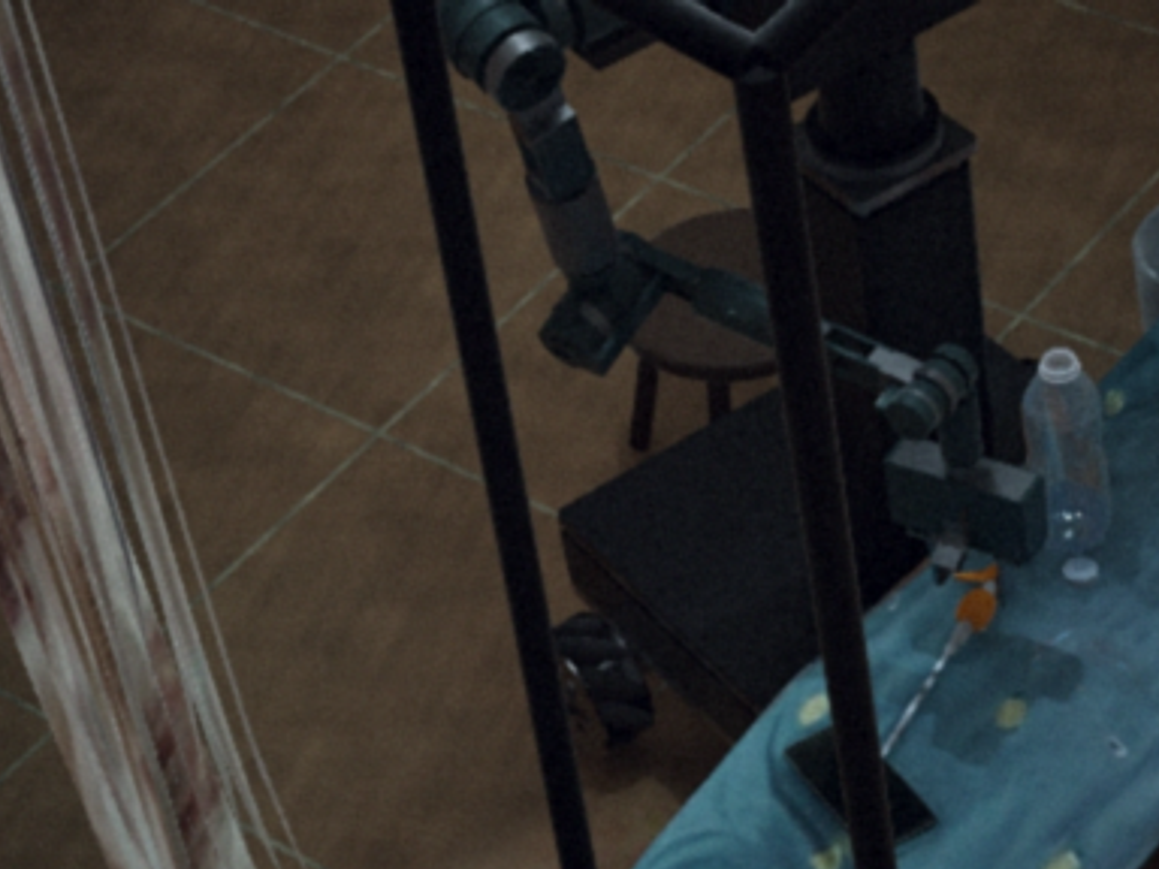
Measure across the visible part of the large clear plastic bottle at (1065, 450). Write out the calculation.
Actual size ≈ 7.3 cm
Edge pixels: (1026, 454), (1101, 447)
Apparent size = sqrt((1101 - 1026)^2 + (454 - 447)^2) = 75 px
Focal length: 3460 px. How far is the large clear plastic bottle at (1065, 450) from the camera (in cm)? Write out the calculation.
Depth = focal length * actual size / apparent size = 3460 * 7.3 / 75 = 336.8 cm
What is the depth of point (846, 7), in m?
2.20
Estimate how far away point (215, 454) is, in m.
4.51
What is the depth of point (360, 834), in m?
3.99
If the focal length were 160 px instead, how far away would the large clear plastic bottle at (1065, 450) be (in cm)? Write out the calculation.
Depth = focal length * actual size / apparent size = 160 * 7.3 / 75 = 15.6 cm
